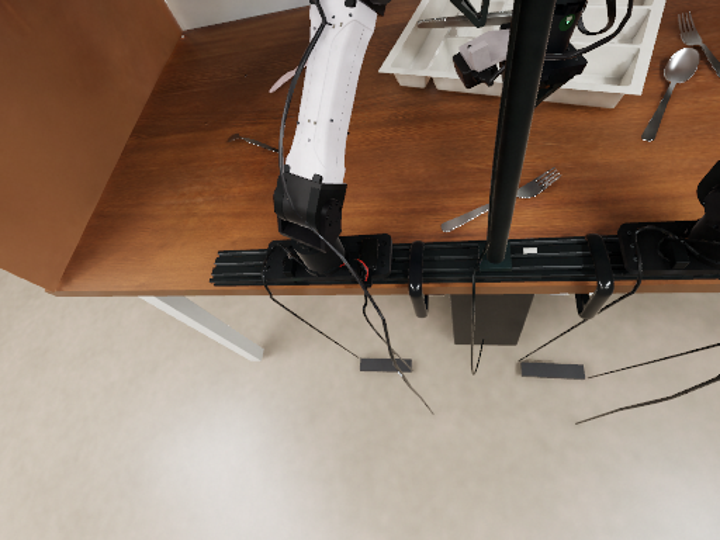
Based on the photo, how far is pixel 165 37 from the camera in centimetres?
104.8

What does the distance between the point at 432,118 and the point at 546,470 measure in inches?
37.39

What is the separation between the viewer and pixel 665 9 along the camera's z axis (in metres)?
0.72

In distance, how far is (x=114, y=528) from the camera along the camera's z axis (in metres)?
1.25

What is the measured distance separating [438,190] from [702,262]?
13.92 inches

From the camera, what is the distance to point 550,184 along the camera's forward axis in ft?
1.95

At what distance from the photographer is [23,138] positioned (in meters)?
0.70

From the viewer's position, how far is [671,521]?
95.4cm

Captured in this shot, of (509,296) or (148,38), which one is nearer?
(509,296)

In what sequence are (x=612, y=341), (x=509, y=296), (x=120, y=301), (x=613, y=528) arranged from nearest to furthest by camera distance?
(x=509, y=296)
(x=613, y=528)
(x=612, y=341)
(x=120, y=301)

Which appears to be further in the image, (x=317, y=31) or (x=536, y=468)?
(x=536, y=468)

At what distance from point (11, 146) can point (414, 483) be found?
1.19 m

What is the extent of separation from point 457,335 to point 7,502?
1644 mm

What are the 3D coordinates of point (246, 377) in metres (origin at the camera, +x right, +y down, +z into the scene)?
(-0.395, 0.376, 1.386)

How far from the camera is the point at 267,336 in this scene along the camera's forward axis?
144.1 centimetres

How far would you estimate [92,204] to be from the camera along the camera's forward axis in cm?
83.4

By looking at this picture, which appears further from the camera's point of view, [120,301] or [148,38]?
[120,301]

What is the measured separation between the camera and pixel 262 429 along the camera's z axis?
4.226ft

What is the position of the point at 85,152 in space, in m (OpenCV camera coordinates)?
(-0.568, -0.243, 0.820)

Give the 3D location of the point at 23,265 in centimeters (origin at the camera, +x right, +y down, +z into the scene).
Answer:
(-59.3, -0.9, 69.8)

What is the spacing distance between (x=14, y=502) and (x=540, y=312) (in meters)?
1.89

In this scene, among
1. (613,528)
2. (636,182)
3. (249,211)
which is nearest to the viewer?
(636,182)

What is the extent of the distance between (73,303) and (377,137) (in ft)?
5.51
